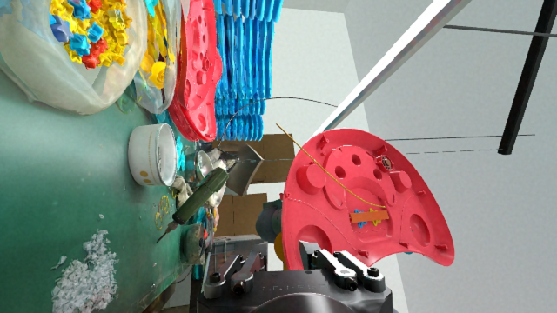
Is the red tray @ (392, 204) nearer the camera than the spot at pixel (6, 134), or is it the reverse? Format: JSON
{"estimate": "spot at pixel (6, 134)"}

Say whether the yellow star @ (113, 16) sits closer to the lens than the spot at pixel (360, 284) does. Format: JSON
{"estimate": false}

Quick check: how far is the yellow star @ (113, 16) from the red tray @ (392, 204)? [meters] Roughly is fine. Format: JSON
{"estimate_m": 0.51}

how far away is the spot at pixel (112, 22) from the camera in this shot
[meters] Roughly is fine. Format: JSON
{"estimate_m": 0.31}

